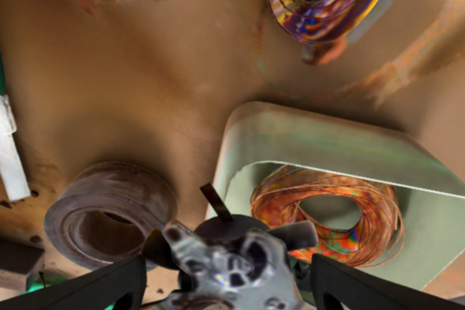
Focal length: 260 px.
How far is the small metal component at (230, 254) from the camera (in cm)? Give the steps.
Physical span ≈ 5.5 cm
Edges: (140, 254), (287, 254)
Apparent span = 287 − 140 = 147 px
Depth = focal length × physical span ÷ apparent span = 260 × 5.5 ÷ 147 = 9.7 cm
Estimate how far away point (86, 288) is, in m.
0.064
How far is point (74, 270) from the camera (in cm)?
26.1
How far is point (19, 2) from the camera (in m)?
0.136
